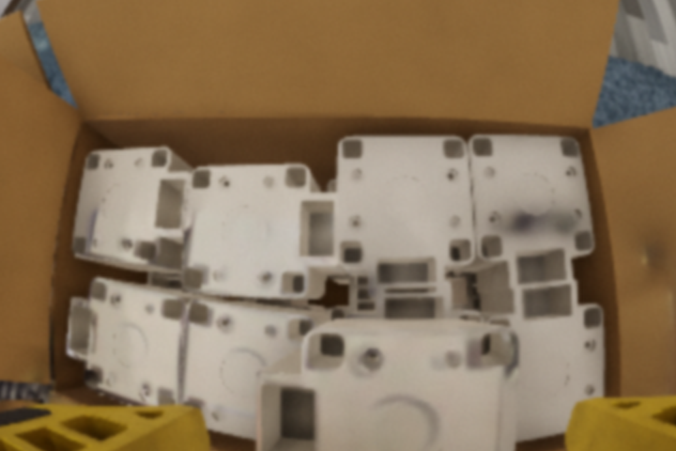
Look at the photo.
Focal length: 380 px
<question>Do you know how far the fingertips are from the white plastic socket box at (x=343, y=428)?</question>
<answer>2.3 centimeters.</answer>
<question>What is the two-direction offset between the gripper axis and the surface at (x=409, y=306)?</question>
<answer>Aligning the claw with the surface at (x=409, y=306) in the tool frame takes 1.4 centimeters to the right and 1.3 centimeters down.</answer>
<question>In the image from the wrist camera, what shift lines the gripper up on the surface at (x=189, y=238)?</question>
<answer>Just 9.0 centimeters to the left and 2.2 centimeters up.</answer>
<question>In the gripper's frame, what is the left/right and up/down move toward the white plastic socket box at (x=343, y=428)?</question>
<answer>Aligning the claw with the white plastic socket box at (x=343, y=428) in the gripper frame takes 1.2 centimeters to the left and 1.1 centimeters down.</answer>
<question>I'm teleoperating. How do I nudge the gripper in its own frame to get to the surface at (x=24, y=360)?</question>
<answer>Using the gripper's own axes, the move from the fingertips to the surface at (x=24, y=360) is 17.1 centimeters to the left, 3.3 centimeters down and 4.0 centimeters forward.</answer>
